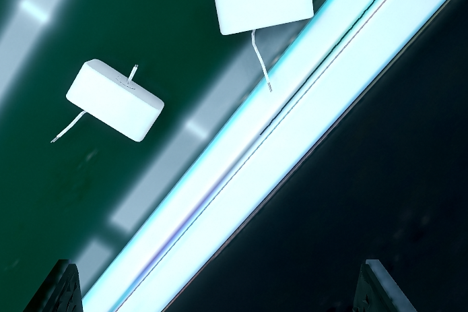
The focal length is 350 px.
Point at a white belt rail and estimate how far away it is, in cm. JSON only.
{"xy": [202, 176], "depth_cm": 18.2}
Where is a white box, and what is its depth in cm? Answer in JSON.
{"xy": [104, 104], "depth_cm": 15.0}
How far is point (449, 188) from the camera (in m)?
0.188
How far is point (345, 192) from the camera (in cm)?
18.8
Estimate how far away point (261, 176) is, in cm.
18.2
